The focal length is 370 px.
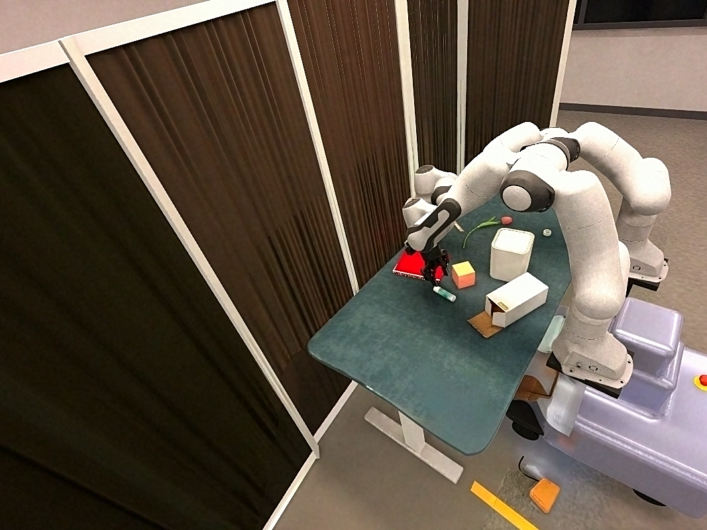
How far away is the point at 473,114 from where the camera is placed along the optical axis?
1974mm

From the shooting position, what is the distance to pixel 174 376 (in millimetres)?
1010

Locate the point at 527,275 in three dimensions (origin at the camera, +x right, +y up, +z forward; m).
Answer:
(0.645, -0.038, 1.312)

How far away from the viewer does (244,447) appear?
1.31 meters

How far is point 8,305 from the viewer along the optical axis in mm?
693

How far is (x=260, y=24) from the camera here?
0.99m

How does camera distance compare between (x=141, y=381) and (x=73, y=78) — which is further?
(x=141, y=381)

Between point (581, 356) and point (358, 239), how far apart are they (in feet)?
3.19

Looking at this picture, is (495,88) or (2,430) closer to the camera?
(2,430)

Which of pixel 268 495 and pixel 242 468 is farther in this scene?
pixel 268 495

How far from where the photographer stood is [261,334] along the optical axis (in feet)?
4.27

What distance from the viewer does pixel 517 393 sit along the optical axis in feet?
4.55

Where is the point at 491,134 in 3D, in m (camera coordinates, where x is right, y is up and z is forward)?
(0.787, 0.741, 2.026)

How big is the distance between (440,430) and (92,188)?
1.03 m

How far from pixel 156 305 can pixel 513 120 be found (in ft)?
6.31

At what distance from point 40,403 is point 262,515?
106.0cm

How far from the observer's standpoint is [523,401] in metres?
1.57
